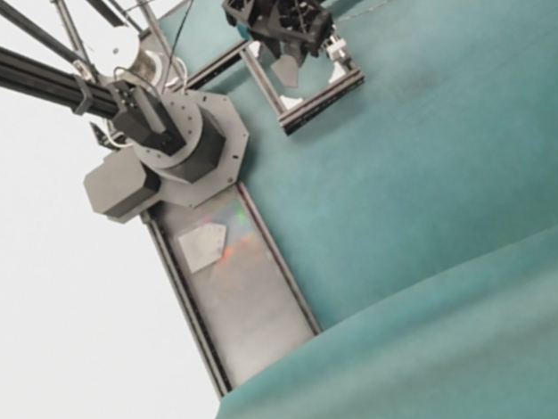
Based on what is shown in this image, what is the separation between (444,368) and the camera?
285 millimetres

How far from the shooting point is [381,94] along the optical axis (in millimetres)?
567

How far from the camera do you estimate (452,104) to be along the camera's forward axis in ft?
1.759

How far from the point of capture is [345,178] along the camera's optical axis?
1.831 feet

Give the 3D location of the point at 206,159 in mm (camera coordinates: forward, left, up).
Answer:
(541, 115, 80)

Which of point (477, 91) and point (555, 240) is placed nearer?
point (555, 240)

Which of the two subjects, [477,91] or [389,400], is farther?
[477,91]

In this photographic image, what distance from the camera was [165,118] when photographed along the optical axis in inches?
19.31

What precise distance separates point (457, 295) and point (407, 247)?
3.66 inches

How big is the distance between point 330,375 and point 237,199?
31.7 centimetres

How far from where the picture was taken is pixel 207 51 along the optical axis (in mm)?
672

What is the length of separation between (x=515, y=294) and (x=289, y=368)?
301mm

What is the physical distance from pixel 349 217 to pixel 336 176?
7.1cm

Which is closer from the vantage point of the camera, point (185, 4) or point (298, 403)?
point (298, 403)

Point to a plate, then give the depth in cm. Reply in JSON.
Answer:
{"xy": [283, 71], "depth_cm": 55.2}

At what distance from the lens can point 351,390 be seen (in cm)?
34.4

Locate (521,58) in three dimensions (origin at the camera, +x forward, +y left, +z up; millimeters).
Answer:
(523, -357, 224)

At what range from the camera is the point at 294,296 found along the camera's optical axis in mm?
528
